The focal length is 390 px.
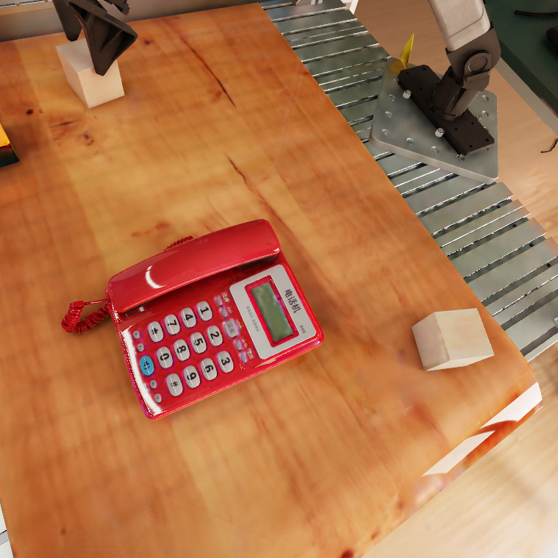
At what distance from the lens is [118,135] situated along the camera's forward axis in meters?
0.565

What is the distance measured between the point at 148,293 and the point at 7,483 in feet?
0.721

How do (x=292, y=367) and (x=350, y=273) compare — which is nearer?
(x=292, y=367)

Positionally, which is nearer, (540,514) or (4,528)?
(4,528)

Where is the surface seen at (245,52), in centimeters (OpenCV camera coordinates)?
(-6.0, -40.3, 69.0)

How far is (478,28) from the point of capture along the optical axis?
20.52 inches

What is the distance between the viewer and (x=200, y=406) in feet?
1.400

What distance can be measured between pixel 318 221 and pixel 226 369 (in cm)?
26.4

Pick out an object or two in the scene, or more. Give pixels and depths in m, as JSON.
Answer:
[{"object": "cube", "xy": [98, 89], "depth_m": 0.562}, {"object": "red coiled telephone cord", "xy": [73, 314], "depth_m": 0.410}]

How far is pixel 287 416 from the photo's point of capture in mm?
438

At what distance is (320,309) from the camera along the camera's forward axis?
501mm

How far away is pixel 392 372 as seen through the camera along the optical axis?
18.95 inches

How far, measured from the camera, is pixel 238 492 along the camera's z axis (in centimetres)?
39.7

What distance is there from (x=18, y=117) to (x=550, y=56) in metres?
1.063

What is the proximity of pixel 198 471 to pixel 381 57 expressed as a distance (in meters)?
0.775

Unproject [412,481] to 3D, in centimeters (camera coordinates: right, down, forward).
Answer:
(15.0, 22.7, 43.5)

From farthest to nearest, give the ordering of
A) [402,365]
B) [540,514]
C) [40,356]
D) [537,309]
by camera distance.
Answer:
[540,514] → [537,309] → [402,365] → [40,356]

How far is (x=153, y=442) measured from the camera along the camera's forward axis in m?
0.404
